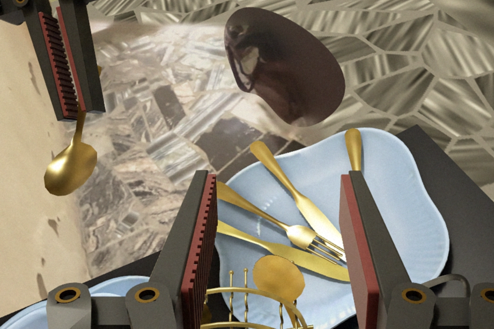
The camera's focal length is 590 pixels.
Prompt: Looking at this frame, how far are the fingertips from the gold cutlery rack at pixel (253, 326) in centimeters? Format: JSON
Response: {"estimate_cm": 18.1}

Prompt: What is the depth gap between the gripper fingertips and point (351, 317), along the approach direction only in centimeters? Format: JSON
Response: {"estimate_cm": 28.7}

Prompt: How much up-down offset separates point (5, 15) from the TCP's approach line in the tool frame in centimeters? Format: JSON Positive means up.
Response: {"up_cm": 3.4}

